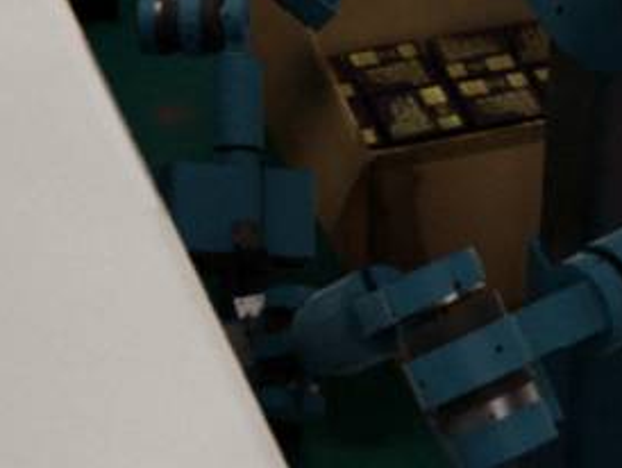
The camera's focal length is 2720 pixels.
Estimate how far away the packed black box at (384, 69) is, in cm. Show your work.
True size ≈ 8.7 cm
Edges: (356, 74), (426, 62)
Size in pixels = √((426 − 356)² + (74 − 62)²) = 71 px
Distance from the camera = focal length × true size / size in pixels = 2720 × 8.7 / 71 = 333.3 cm
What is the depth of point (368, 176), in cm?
281.5
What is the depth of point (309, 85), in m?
2.95
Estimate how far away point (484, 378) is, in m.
1.89
